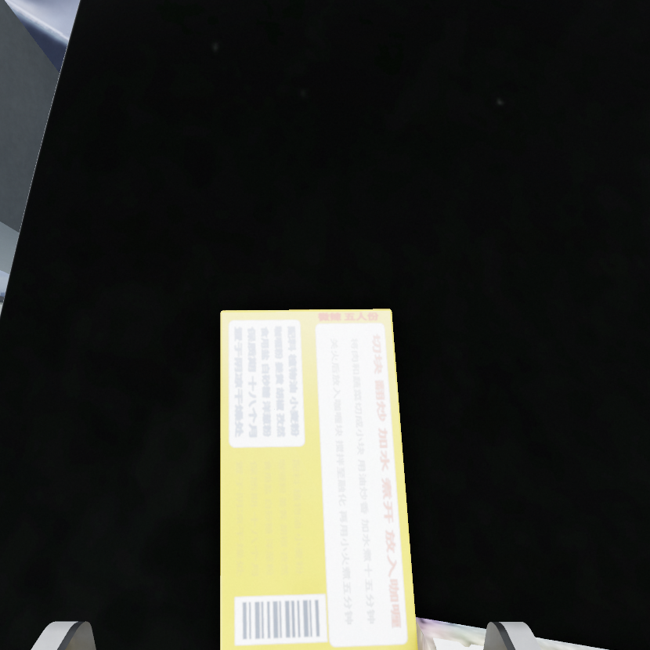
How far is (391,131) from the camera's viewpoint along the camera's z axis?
21.7 cm

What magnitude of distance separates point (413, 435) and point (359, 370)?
42 mm

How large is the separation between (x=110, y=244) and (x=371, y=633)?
8.04 inches

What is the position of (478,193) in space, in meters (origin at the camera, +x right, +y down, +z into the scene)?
(0.075, -0.063, 0.211)

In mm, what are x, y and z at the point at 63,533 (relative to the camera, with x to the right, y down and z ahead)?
(-115, 91, 174)

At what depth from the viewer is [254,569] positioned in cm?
15.7

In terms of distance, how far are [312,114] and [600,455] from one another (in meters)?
0.21

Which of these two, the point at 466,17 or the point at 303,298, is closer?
the point at 303,298

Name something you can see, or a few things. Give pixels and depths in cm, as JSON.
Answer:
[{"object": "yellow box", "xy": [336, 585], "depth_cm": 15.8}]

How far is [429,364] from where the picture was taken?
194 mm

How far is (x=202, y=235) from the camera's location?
203 millimetres

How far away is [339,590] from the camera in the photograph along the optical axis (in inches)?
6.21

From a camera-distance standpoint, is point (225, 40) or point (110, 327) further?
point (225, 40)

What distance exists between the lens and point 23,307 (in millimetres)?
194

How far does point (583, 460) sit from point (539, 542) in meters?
0.04

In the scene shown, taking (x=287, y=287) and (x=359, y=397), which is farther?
(x=287, y=287)

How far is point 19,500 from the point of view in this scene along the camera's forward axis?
17.6cm

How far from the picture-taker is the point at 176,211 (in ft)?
0.67
